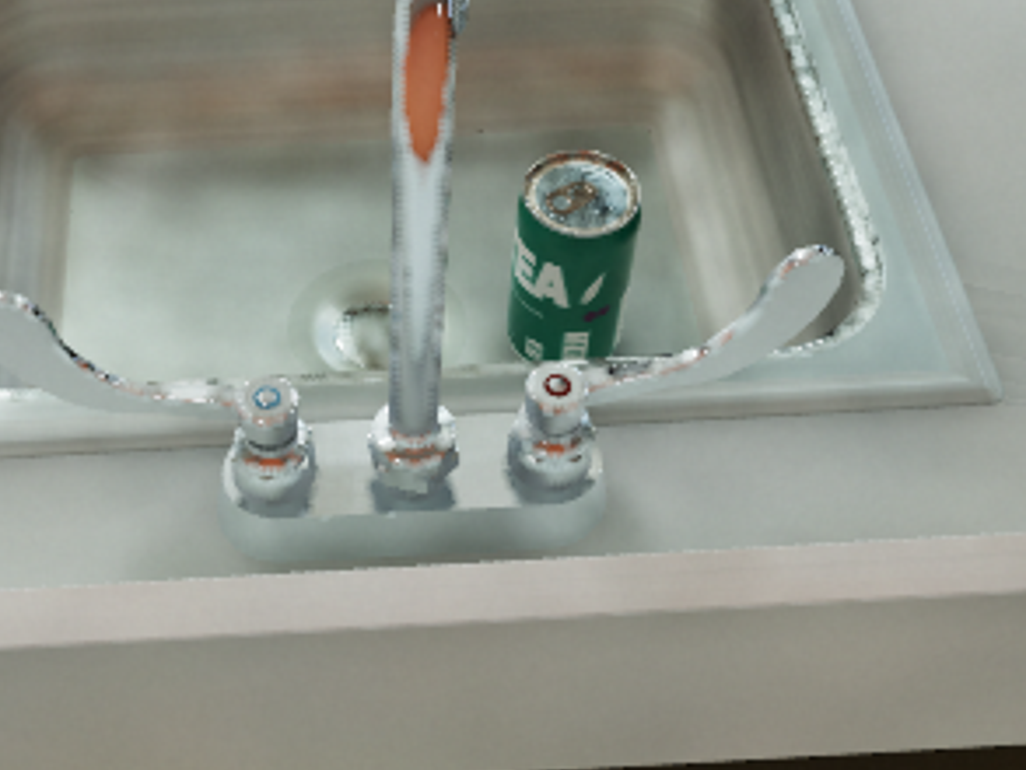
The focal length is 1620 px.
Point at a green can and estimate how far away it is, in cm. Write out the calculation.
Pixel: (558, 281)
Endpoints: (514, 251), (633, 262)
Apparent size = √((633 - 514)² + (262 - 251)²) = 120 px
True size ≈ 5.4 cm
Distance = focal length × true size / apparent size = 1620 × 5.4 / 120 = 72.9 cm
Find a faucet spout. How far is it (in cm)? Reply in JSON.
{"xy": [414, 183], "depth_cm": 47.5}
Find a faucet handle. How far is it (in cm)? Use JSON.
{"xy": [772, 323], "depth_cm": 57.4}
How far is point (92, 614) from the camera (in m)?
0.48
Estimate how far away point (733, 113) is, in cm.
87.4
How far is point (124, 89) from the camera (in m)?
0.92
